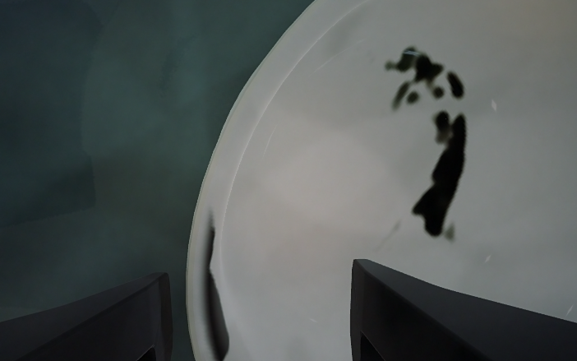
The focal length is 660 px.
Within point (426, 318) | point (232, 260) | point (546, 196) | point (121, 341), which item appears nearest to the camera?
point (426, 318)

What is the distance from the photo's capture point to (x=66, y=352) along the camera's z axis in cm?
6.6

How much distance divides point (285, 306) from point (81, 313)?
8.4 centimetres

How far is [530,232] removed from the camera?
17.1 centimetres

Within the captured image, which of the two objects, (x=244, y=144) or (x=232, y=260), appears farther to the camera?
(x=232, y=260)

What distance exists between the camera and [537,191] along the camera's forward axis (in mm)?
170

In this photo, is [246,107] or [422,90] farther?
[422,90]

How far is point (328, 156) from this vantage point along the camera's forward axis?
15.4cm

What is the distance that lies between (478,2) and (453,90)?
0.028 meters

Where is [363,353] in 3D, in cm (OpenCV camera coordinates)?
(1.2, 2.7, 10.2)

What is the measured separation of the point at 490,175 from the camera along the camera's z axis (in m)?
0.174

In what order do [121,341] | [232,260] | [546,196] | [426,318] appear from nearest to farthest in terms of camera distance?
[426,318] → [121,341] → [232,260] → [546,196]

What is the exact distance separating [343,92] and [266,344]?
0.059 m

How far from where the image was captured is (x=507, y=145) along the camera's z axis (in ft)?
0.558

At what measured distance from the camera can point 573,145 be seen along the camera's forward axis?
161mm

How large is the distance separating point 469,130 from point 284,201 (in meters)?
0.053

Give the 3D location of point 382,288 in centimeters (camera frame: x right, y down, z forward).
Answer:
(1.2, 1.3, 8.2)

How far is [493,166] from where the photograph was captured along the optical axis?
0.173m

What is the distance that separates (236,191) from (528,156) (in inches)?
3.10

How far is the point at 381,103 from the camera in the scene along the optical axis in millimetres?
156

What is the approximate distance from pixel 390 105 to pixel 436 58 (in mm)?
16

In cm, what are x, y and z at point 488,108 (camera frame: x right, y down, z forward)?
(5.1, -1.8, 16.6)

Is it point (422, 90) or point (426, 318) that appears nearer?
point (426, 318)
